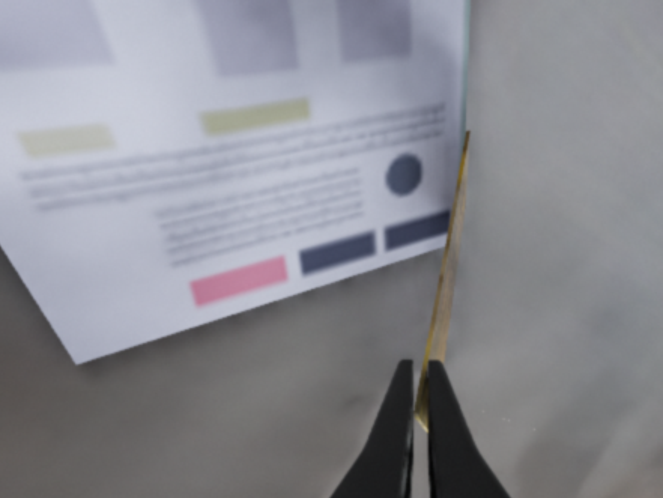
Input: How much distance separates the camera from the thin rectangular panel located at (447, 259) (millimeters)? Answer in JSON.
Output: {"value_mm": 135}
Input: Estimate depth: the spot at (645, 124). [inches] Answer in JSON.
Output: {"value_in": 8.2}
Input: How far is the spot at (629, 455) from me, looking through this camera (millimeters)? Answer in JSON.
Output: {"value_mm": 337}
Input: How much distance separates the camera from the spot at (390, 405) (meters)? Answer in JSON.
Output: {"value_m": 0.104}
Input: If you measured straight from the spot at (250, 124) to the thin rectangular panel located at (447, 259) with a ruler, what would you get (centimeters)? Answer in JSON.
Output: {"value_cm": 6.4}
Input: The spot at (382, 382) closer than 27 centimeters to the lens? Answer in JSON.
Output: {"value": true}
